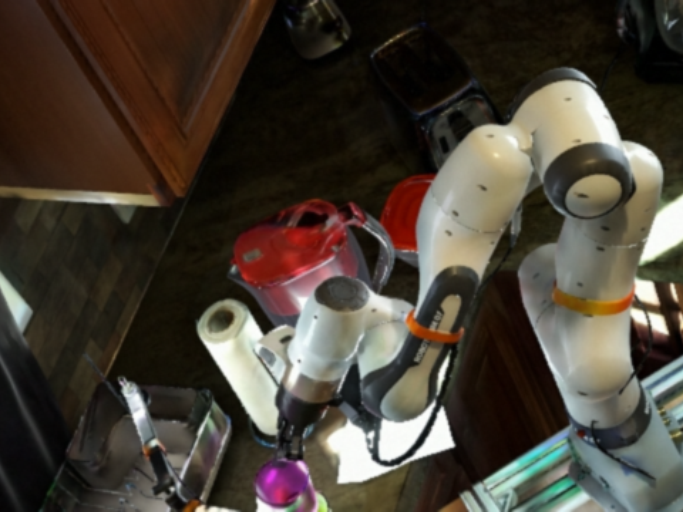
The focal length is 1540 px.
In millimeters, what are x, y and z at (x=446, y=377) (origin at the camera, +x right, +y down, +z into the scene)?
(135, 157, 1979)

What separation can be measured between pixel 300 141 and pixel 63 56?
3.247ft

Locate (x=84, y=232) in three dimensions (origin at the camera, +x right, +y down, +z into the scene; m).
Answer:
(-0.441, -0.040, 2.636)

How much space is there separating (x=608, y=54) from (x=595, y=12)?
0.12 m

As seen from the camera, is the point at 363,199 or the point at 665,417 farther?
the point at 363,199

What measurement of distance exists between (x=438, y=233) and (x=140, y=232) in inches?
39.07

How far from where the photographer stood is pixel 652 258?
97.68 inches

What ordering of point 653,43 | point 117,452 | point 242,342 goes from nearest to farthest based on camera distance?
1. point 242,342
2. point 117,452
3. point 653,43

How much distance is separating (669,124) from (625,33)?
174 millimetres

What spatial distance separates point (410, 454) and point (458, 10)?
4.108ft

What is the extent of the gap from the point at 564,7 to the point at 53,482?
50.89 inches

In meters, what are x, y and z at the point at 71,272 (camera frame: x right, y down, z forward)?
(-0.458, 0.028, 2.610)

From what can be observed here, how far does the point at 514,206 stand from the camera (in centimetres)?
190.7

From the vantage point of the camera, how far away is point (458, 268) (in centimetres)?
192.3

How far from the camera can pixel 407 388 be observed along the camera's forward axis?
2.00m

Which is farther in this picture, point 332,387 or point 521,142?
point 332,387

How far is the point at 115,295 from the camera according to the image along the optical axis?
273.1 centimetres

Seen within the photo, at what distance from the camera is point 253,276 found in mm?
2377

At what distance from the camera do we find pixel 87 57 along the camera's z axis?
1981mm

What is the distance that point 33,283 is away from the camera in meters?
2.52

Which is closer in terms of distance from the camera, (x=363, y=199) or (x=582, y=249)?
(x=582, y=249)

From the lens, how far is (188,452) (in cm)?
249.7

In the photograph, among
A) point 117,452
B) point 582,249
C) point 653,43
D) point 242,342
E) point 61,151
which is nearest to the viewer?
point 582,249
